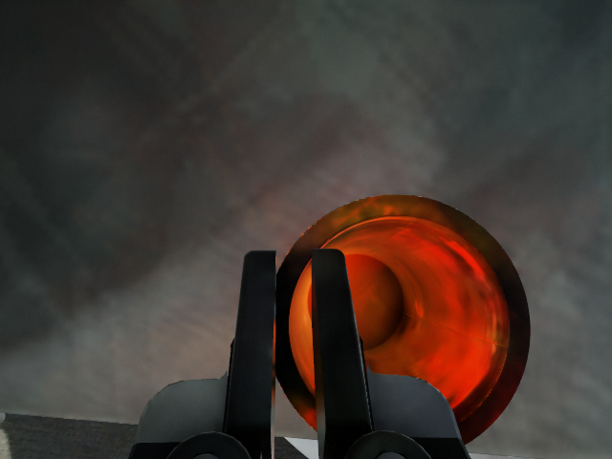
Quick one: how much further out is the point at (47, 182) than the point at (492, 317), in cm? Answer: Approx. 5.6 cm
Does the point at (262, 204) sit beyond the 9 cm mark from the camera? Write 1 for yes and 0 for no. Answer: 1
What's the distance from my viewpoint to the point at (180, 276), in cm? Answer: Approx. 15.1 cm
Need depth of the point at (200, 349) from the camera. (in cm) Answer: Approx. 14.8 cm
Would you say the point at (216, 281) lies more than 8 cm from where the camera is? Write 1 for yes and 0 for no. Answer: 1
